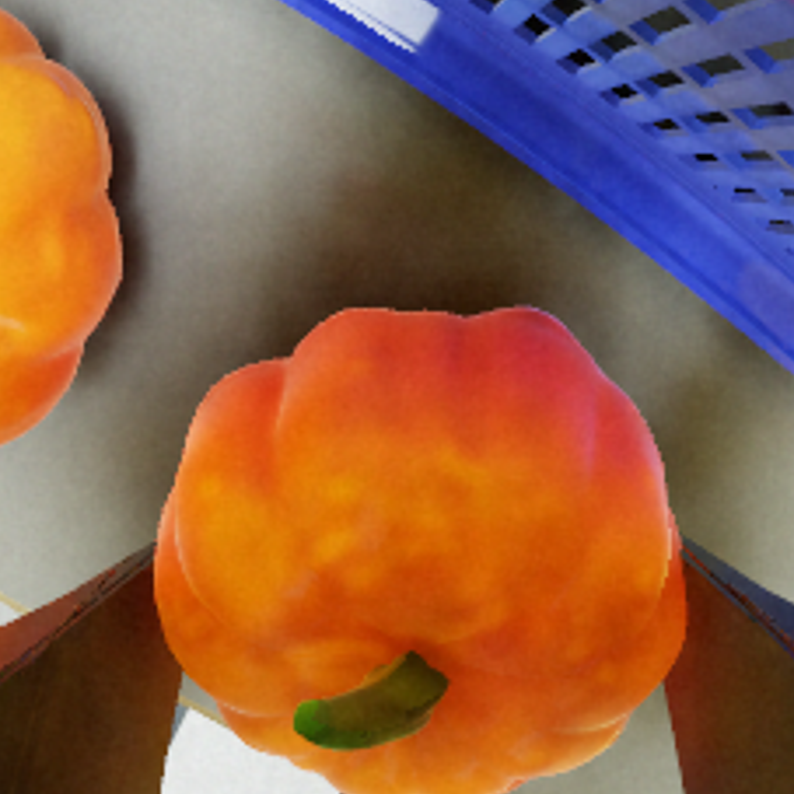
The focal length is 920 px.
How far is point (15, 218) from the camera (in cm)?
10.6
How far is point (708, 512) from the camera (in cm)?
17.6
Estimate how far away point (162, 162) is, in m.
0.137
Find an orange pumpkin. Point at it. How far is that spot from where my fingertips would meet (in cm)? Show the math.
Where the fingertips would meet: pixel (415, 524), depth ≈ 14.6 cm
Orange pumpkin: pixel (424, 515), depth ≈ 10.4 cm
Forward = object depth − fingertip depth = 10.4 − 14.6 = -4.2 cm
Right of the fingertips ≈ 0.3 cm
Down from the fingertips ≈ -0.1 cm
Distance = √(forward² + right² + down²) = √((-4.2)² + 0.3² + (-0.1)²) = 4.2 cm
